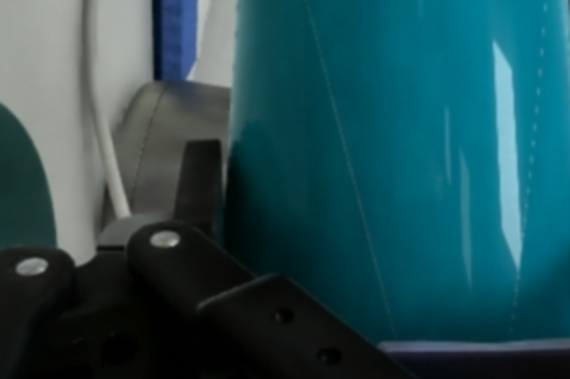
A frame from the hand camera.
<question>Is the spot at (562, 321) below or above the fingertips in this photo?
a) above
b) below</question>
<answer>b) below</answer>
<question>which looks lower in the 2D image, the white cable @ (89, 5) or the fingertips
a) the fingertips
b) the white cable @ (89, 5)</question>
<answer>a) the fingertips</answer>
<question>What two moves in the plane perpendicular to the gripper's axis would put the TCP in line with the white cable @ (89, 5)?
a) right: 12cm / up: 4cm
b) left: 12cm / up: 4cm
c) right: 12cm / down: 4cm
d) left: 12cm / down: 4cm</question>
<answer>d) left: 12cm / down: 4cm</answer>
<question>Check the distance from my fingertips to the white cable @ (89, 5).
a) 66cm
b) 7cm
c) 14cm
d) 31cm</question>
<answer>d) 31cm</answer>
